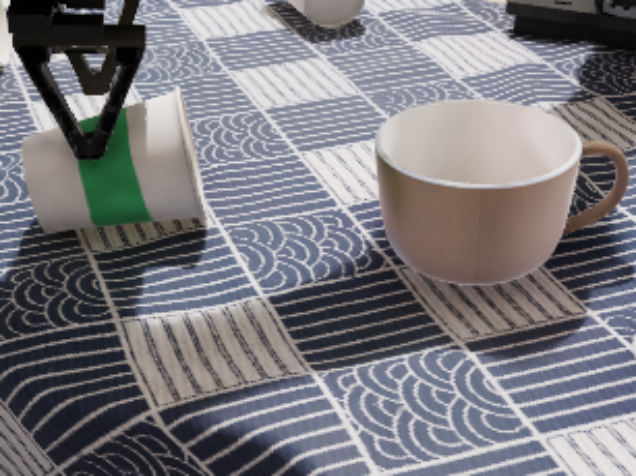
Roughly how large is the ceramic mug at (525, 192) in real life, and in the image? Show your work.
Physical size ≈ 13.4 cm
Opposite edges: (379, 192), (625, 192)
Apparent size = 625 - 379 = 246 px
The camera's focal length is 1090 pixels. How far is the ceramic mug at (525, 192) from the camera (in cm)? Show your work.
Distance from the camera = focal length · physical size / apparent size = 1090 · 13.4 / 246 = 59.4 cm
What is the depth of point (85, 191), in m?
0.594
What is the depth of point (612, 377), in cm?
50.2
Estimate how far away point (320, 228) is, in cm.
62.6
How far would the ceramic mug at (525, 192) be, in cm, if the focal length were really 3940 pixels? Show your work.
Distance from the camera = focal length · physical size / apparent size = 3940 · 13.4 / 246 = 214.6 cm
